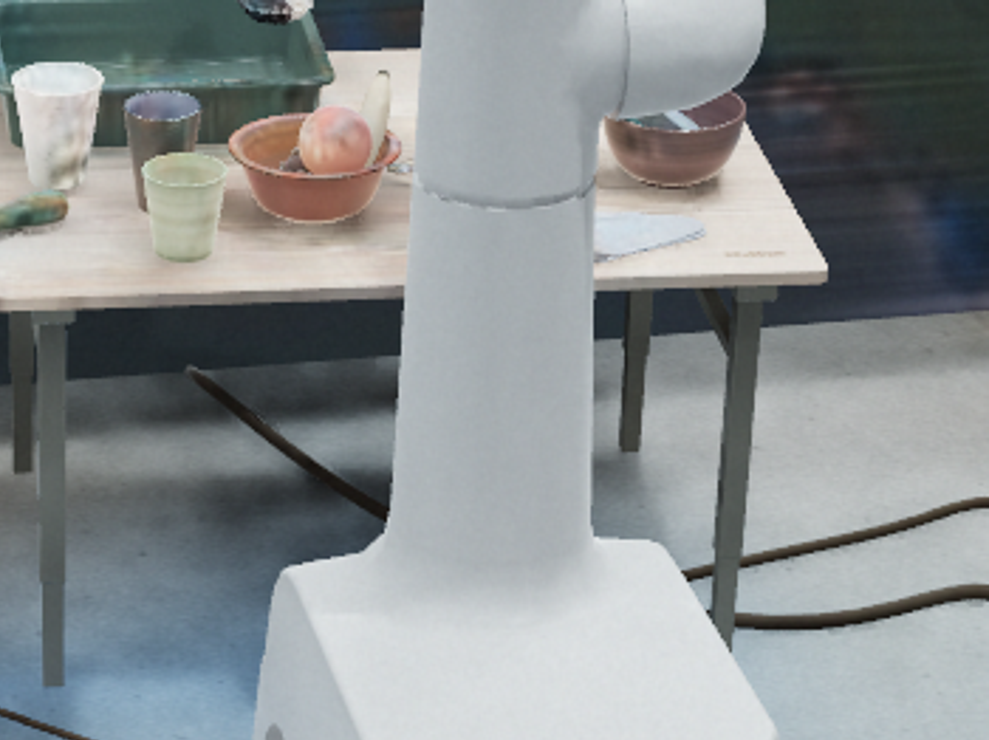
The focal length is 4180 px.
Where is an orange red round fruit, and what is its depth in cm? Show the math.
Location: (323, 151)
Edge pixels: (299, 139), (372, 139)
Apparent size = 372 − 299 = 73 px
Real size ≈ 6.9 cm
Distance = focal length × real size / apparent size = 4180 × 6.9 / 73 = 395.1 cm
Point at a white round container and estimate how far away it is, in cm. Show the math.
Location: (63, 159)
Edge pixels: (57, 62), (57, 189)
Apparent size = 189 − 62 = 127 px
Real size ≈ 12.9 cm
Distance = focal length × real size / apparent size = 4180 × 12.9 / 127 = 424.6 cm
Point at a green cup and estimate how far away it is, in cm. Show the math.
Location: (168, 187)
Edge pixels: (185, 152), (185, 262)
Apparent size = 262 − 152 = 110 px
Real size ≈ 11.0 cm
Distance = focal length × real size / apparent size = 4180 × 11.0 / 110 = 418.0 cm
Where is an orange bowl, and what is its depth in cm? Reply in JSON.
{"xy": [258, 159], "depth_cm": 408.1}
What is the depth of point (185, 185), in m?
3.982
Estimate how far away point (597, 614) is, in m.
3.635
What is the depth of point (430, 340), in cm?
355.6
